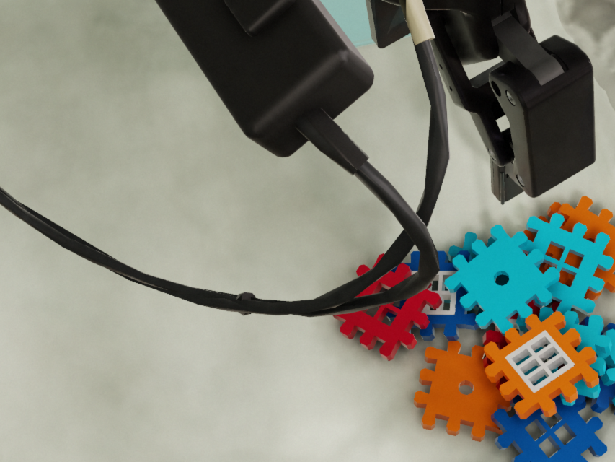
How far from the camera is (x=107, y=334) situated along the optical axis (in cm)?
66.0

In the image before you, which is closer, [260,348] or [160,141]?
[260,348]

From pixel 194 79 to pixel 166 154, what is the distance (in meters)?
0.054

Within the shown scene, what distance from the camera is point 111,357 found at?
2.142ft

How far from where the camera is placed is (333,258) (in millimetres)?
675

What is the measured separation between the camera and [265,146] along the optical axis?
34.4 cm

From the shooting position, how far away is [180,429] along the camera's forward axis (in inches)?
24.87

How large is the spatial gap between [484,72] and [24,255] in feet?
1.073

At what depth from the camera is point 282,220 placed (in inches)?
27.09

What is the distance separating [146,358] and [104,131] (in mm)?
147

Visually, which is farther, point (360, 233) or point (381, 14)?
point (360, 233)

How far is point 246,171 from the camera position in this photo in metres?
0.705

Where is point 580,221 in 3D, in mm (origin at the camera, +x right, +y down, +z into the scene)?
(144, -5, 659)

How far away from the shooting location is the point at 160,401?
0.640 m

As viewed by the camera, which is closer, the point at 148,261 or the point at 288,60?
the point at 288,60

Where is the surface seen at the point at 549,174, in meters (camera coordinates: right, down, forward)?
(0.084, -0.020, 0.433)

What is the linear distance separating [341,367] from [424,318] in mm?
50
